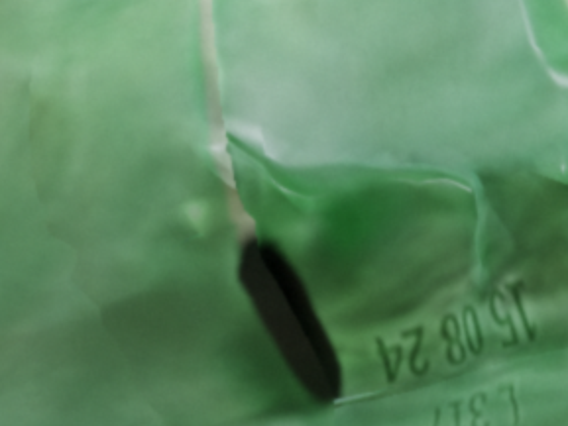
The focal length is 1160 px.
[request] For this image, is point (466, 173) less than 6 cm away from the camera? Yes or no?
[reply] no
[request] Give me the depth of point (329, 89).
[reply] 8.7 cm or so.
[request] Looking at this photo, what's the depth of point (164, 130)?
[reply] 8.4 cm.
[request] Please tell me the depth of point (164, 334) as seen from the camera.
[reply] Point (164, 334) sits about 9.1 cm away.
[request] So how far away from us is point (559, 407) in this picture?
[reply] Around 9.0 cm.
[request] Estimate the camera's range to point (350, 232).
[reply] It's about 8.4 cm away.
